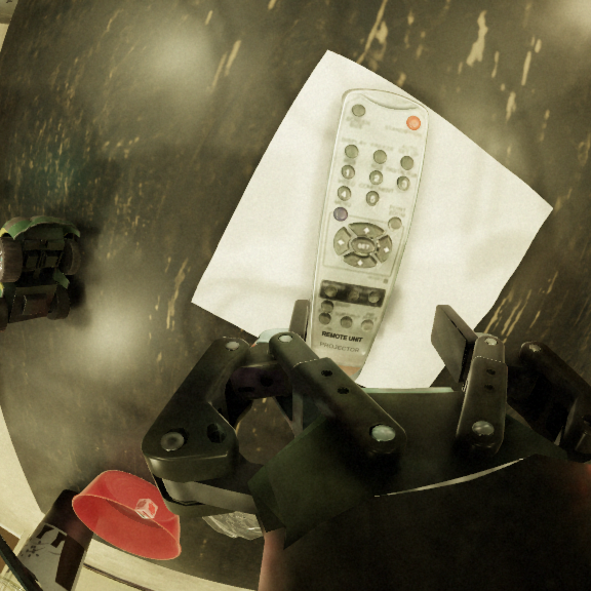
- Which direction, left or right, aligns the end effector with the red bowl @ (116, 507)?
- Left
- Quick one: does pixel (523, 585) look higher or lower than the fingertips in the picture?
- Lower
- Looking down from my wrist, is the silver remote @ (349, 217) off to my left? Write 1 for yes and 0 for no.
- 1
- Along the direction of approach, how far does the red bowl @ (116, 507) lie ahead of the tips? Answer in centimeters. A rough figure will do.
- 2 cm
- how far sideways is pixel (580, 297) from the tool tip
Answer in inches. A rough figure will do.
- 7 in right
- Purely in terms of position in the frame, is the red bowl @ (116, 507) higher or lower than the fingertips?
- Lower
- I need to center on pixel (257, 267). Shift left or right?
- Left
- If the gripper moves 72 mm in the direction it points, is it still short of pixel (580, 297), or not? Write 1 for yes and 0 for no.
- 0
